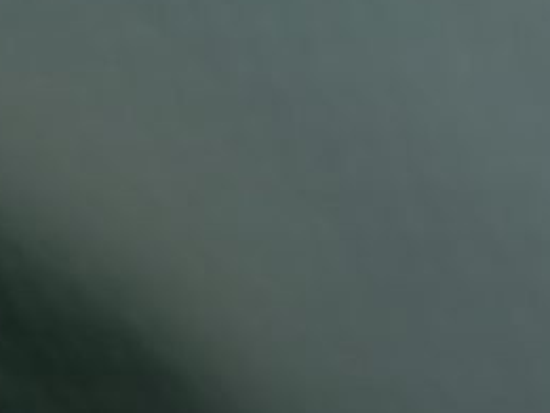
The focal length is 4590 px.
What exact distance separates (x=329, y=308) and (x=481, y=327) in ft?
0.114

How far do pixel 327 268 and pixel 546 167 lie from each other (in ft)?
0.209

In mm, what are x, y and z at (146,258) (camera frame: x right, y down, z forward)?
(-22, 9, 773)

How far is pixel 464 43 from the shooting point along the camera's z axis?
0.683 meters

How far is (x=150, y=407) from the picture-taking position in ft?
2.642

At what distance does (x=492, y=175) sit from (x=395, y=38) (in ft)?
0.084

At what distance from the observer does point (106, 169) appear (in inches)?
30.03

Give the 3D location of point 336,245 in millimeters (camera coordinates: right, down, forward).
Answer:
(10, 6, 734)

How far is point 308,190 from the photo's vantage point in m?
0.730

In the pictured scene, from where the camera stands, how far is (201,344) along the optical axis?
0.780m

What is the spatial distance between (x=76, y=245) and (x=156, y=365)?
1.04 inches

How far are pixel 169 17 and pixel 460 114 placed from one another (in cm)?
5.6

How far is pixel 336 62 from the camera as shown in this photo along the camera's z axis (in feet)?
2.313

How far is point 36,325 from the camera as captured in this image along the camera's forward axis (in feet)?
2.663

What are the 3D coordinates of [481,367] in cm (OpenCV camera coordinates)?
(3.3, 2.5, 72.7)

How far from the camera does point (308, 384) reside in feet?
2.510

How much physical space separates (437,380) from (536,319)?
0.109 feet

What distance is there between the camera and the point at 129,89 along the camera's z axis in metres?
0.743
